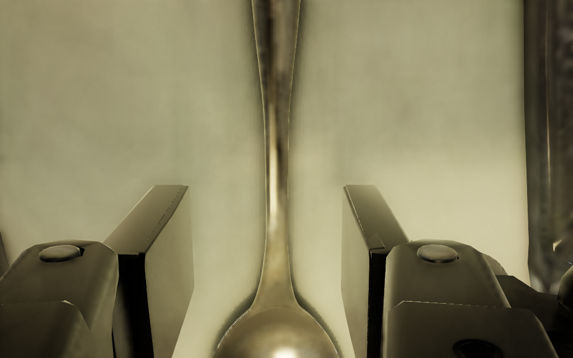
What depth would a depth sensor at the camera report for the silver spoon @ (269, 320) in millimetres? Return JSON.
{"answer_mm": 163}

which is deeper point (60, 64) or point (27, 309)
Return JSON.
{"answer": "point (60, 64)"}

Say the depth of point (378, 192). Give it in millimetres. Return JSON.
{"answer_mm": 107}

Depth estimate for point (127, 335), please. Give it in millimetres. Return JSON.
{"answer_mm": 78}

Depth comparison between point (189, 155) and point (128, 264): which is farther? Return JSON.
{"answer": "point (189, 155)"}

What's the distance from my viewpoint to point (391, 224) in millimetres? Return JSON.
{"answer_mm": 89}

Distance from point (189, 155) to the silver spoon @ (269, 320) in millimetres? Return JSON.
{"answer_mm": 49}

